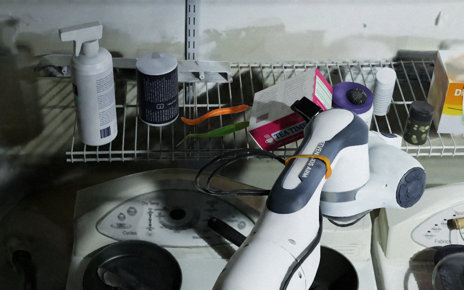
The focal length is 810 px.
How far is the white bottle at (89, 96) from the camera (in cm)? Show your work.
Physical span ≈ 7.8 cm
Opposite edges: (73, 98), (114, 94)
Apparent span = √((114 - 73)² + (98 - 94)²) = 41 px
Depth = focal length · physical span / apparent span = 810 · 7.8 / 41 = 154.1 cm
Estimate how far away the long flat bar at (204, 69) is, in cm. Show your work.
Physical span ≈ 4.8 cm
Opposite edges: (204, 82), (205, 60)
Apparent span = √((205 - 204)² + (82 - 60)²) = 22 px
Depth = focal length · physical span / apparent span = 810 · 4.8 / 22 = 176.7 cm
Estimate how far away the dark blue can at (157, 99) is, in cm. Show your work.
Physical span ≈ 15.4 cm
Opposite edges: (156, 51), (159, 126)
Apparent span = √((159 - 156)² + (126 - 51)²) = 75 px
Depth = focal length · physical span / apparent span = 810 · 15.4 / 75 = 166.3 cm
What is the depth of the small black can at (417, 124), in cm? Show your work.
Physical span ≈ 9.2 cm
Opposite edges: (413, 144), (424, 101)
Apparent span = √((424 - 413)² + (144 - 101)²) = 44 px
Depth = focal length · physical span / apparent span = 810 · 9.2 / 44 = 169.4 cm
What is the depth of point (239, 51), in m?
1.850
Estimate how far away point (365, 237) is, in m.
1.804
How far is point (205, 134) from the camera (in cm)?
164.8
